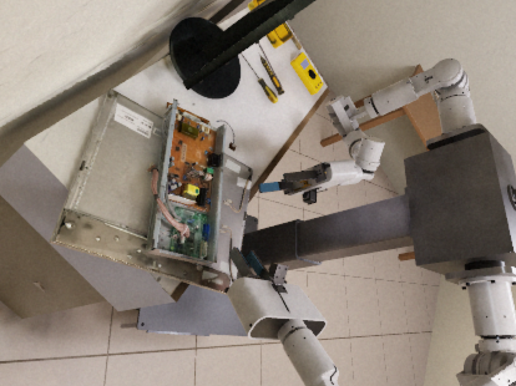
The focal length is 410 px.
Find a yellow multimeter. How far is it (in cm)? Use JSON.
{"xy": [313, 81], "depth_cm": 128.2}
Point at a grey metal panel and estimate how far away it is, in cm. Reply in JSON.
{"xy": [121, 158], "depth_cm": 74.1}
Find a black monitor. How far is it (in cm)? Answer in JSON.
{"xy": [207, 74], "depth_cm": 77.3}
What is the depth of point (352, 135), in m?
1.202
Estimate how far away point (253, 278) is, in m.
0.685
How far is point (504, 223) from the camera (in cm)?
91.4
